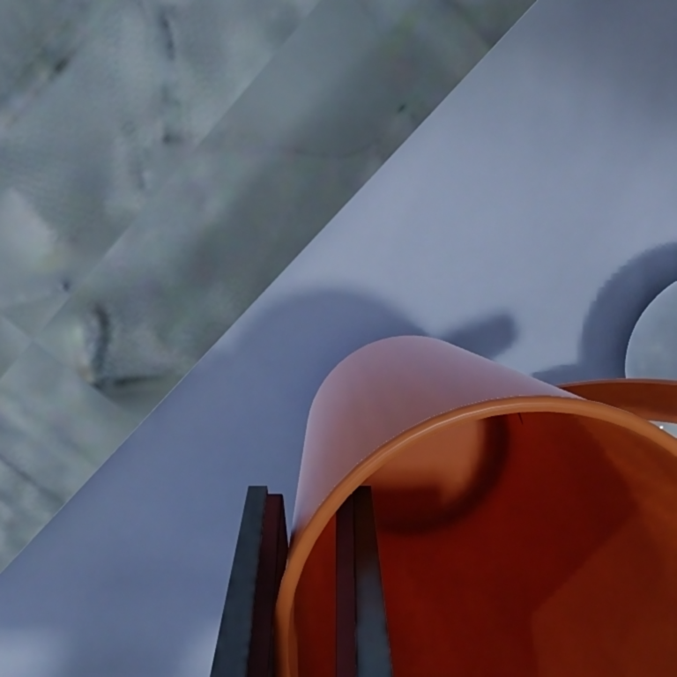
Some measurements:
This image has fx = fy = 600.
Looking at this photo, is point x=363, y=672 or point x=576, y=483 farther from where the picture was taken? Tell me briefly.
Farther: point x=576, y=483
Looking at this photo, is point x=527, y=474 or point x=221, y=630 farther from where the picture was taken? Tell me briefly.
Farther: point x=527, y=474
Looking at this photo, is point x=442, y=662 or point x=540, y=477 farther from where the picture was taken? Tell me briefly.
Farther: point x=540, y=477
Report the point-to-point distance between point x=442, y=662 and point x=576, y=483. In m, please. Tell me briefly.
approx 0.056 meters
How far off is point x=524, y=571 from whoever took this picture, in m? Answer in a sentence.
The depth is 0.163 meters.
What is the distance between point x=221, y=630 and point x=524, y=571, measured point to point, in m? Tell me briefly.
Around 0.101 meters.
